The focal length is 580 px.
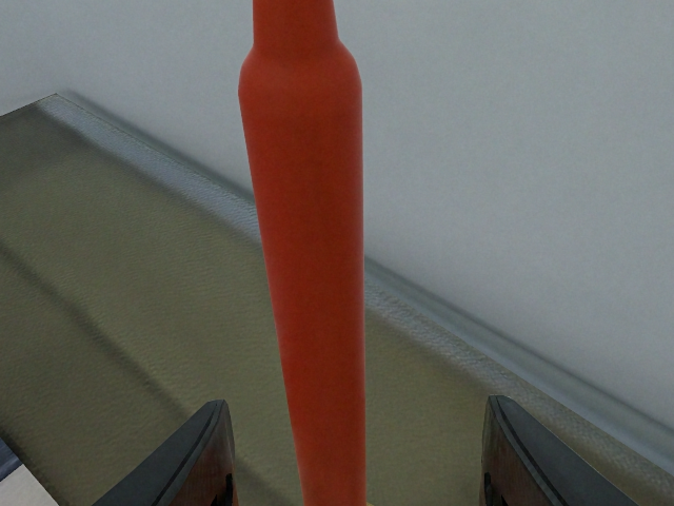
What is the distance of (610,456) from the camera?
23.5 centimetres

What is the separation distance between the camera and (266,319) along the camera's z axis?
0.966 feet

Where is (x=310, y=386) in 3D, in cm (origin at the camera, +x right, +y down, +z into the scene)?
(-0.4, 1.8, 7.7)

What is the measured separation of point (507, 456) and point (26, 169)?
407mm

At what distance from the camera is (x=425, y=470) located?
23.4 centimetres

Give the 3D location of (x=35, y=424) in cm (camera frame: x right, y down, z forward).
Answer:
(-13.2, 7.5, 25.5)

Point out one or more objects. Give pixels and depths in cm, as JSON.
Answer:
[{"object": "red candle", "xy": [291, 97], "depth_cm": 4.9}]

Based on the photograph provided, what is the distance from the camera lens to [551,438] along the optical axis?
82 mm

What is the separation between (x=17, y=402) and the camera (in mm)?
264

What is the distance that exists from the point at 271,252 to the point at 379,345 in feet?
0.73

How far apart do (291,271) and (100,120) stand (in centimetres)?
43.4

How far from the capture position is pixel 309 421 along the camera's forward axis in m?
0.08

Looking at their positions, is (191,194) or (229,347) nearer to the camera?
(229,347)

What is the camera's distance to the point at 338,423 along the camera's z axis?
0.08 m

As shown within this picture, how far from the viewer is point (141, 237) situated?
34.4cm

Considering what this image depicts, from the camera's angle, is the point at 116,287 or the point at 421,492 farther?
the point at 116,287

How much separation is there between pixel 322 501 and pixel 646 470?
18.5cm

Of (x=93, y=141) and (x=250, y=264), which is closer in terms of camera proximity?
(x=250, y=264)
